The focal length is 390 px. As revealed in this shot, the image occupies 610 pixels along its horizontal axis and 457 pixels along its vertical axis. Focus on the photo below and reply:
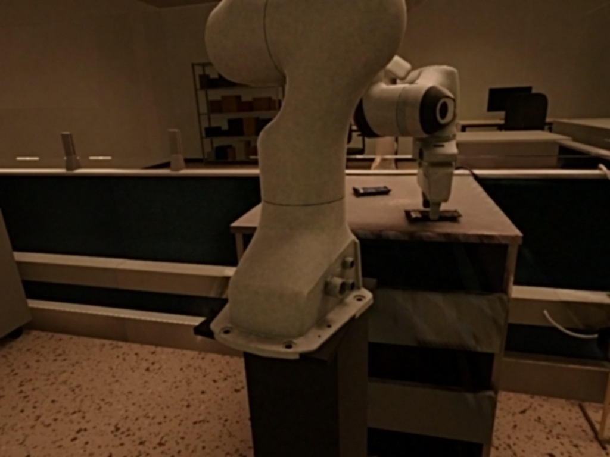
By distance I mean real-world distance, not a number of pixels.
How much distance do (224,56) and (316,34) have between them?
0.455ft

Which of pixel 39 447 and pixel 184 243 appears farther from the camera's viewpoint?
pixel 184 243

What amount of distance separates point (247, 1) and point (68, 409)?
1.71m

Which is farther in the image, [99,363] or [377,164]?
[377,164]

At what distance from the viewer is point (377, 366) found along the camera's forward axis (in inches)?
44.87

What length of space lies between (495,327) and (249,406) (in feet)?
1.75

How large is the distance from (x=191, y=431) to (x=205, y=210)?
87.4 centimetres

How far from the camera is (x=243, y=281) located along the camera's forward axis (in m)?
0.45

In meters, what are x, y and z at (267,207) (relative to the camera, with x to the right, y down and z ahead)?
(-0.046, -0.025, 0.483)

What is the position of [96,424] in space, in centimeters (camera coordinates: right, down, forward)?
(-78.0, 73.3, 146.0)

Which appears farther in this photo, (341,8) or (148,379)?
(148,379)

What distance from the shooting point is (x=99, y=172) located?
5.763 ft

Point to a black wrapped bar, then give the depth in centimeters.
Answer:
[448, 214], 84.6 centimeters

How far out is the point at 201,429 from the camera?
55.70 inches

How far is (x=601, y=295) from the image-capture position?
1390 mm

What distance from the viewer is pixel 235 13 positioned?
0.44 m

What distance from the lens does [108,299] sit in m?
2.04

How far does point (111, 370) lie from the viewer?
5.777ft
